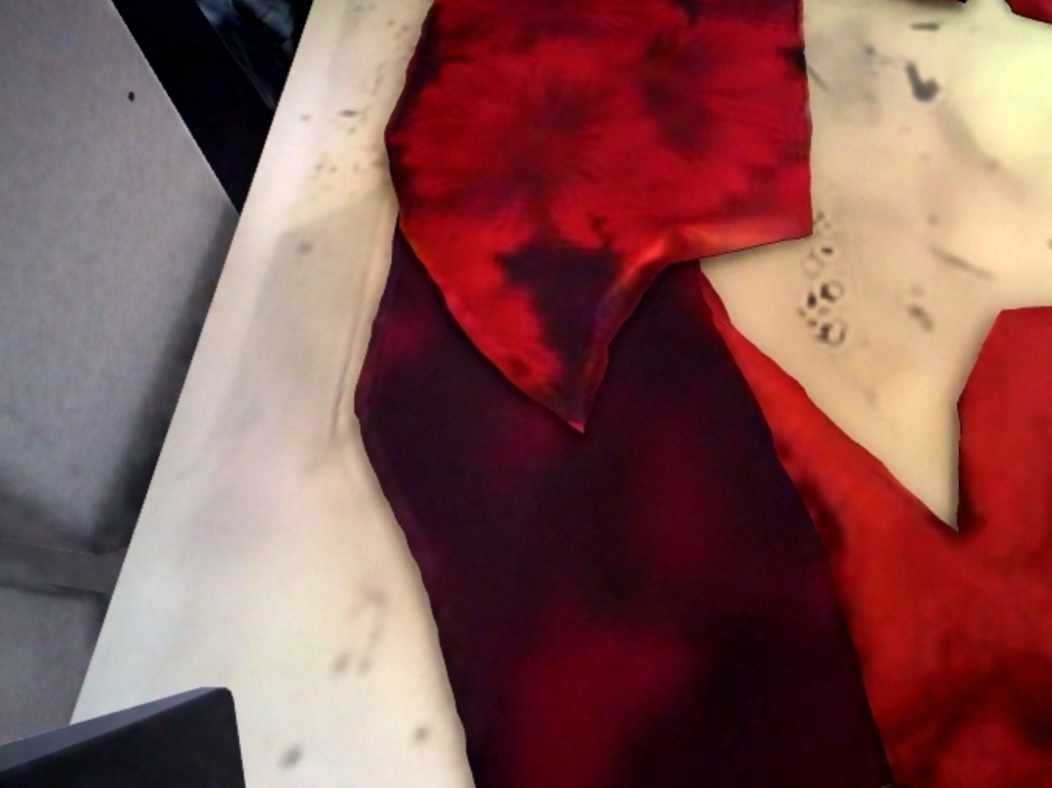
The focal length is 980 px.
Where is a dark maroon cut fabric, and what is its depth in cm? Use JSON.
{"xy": [627, 633], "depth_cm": 37.9}
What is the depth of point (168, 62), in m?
1.699
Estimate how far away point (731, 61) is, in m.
0.517
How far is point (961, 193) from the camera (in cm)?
48.4
